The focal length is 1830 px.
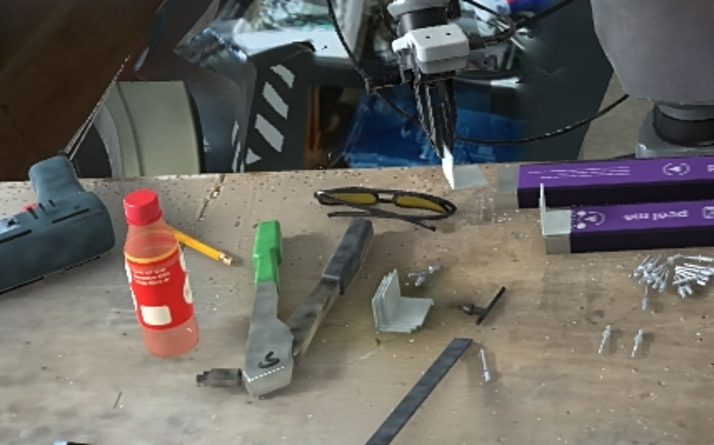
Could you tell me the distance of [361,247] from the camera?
1.814 m

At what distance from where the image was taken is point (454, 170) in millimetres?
1756

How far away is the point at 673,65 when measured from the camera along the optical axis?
190.7cm

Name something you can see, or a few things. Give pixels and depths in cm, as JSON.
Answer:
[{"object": "long purple beam", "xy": [568, 232], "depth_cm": 178.4}, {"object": "black glasses", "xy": [367, 202], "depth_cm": 190.7}, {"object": "rivet gun", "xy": [264, 375], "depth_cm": 165.1}]

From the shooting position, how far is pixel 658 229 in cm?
176.8

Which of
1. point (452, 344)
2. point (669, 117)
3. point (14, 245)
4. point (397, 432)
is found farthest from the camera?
point (669, 117)

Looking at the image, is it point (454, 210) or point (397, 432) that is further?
point (454, 210)

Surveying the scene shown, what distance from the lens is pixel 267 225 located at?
73.39 inches

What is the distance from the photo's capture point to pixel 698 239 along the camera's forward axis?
176.4cm

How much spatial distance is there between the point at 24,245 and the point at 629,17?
2.158 ft

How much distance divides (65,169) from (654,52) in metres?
0.639

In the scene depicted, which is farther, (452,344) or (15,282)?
(15,282)

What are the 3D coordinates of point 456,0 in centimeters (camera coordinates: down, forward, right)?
(-21.1, 173.9, 9.5)

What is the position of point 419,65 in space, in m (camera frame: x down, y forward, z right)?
(-0.144, 1.677, 0.057)

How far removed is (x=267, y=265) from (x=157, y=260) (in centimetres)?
16.0

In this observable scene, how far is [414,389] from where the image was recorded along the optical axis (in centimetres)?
159.6

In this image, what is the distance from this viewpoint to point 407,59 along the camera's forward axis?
5.649 feet

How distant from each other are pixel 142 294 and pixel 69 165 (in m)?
0.343
